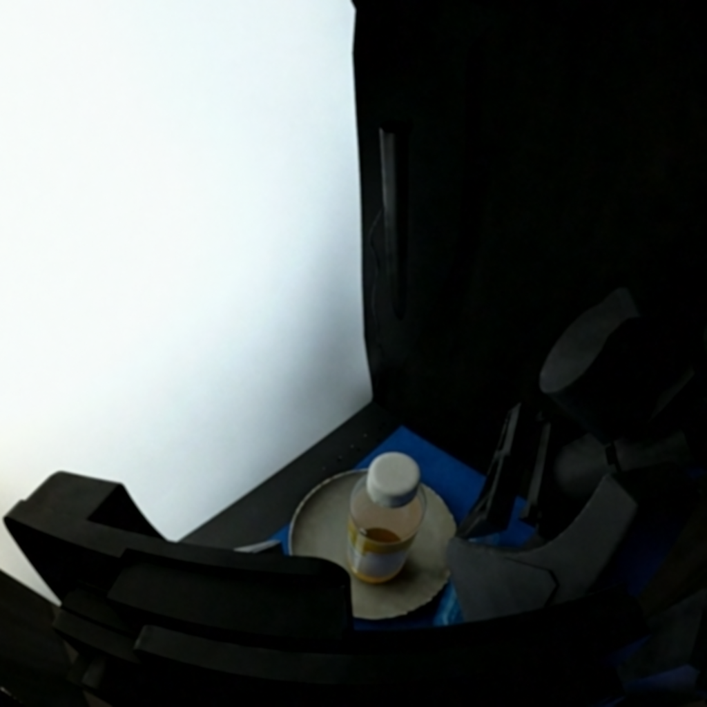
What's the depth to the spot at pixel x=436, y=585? 33.3cm
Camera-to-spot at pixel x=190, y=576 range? 3.4cm
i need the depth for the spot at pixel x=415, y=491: 25.0cm
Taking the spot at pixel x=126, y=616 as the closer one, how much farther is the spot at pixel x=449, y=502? 41.0cm
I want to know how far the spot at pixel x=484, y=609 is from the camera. 9.1cm
